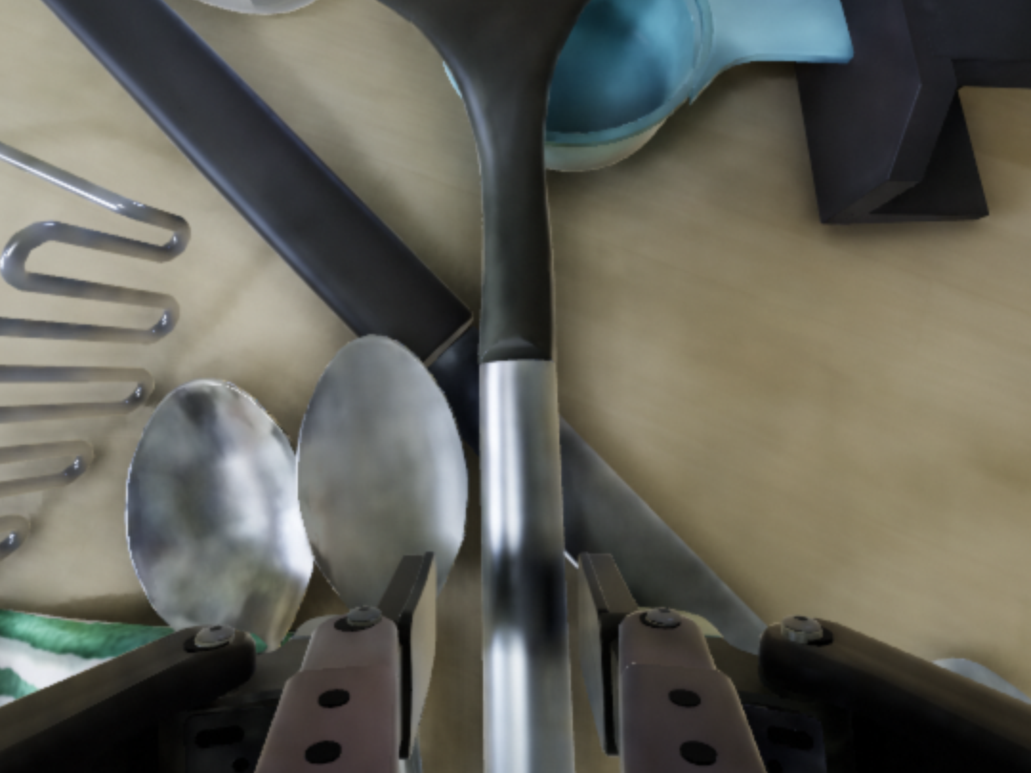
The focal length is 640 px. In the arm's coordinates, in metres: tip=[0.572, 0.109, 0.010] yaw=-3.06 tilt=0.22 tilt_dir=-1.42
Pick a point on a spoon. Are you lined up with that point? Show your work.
Spoon: at (413, 476)
Going straight down, the gripper lands at: (506, 596)
Gap right in the picture: about -0.024 m
Gap up in the picture: about 0.028 m
Picture right, in the arm's axes = (cos(yaw), sin(yaw)) = (cos(-3.06), sin(-3.06)) = (-0.997, -0.082)
Picture up, in the arm's axes = (-sin(yaw), cos(yaw)) = (0.082, -0.997)
Move = gap right * picture right + gap up * picture up = -0.024 * (-0.997, -0.082) + 0.028 * (0.082, -0.997) = (0.026, -0.026) m
Target = tip + move = (0.572, 0.109) + (0.026, -0.026) = (0.598, 0.083) m
Distance to move = sqrt(0.026^2 + (-0.026)^2) = 0.037 m
Lined up (within 0.02 m)? 0.037 >= 0.02, so no
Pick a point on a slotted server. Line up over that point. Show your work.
Slotted server: at (212, 117)
Going straight down, the gripper lands at: (506, 596)
Gap right in the picture: about -0.077 m
Gap up in the picture: about 0.118 m
Picture right, in the arm's axes = (cos(yaw), sin(yaw)) = (cos(-3.06), sin(-3.06)) = (-0.997, -0.082)
Picture up, in the arm's axes = (-sin(yaw), cos(yaw)) = (0.082, -0.997)
Move = gap right * picture right + gap up * picture up = -0.077 * (-0.997, -0.082) + 0.118 * (0.082, -0.997) = (0.086, -0.111) m
Target = tip + move = (0.572, 0.109) + (0.086, -0.111) = (0.658, -0.002) m
Distance to move = sqrt(0.086^2 + (-0.111)^2) = 0.140 m
Lined up already (within 0.02 m)? 0.140 >= 0.02, so no
